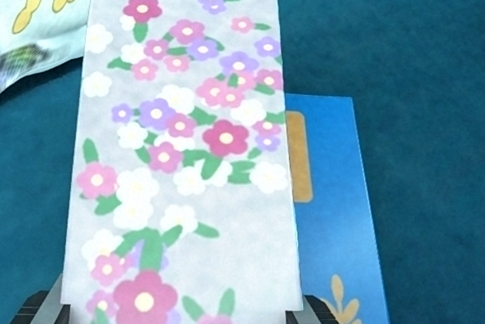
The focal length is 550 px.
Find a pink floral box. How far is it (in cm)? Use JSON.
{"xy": [192, 123], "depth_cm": 15.0}
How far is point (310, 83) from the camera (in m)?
0.33
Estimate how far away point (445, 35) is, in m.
0.35
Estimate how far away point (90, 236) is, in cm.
13.5
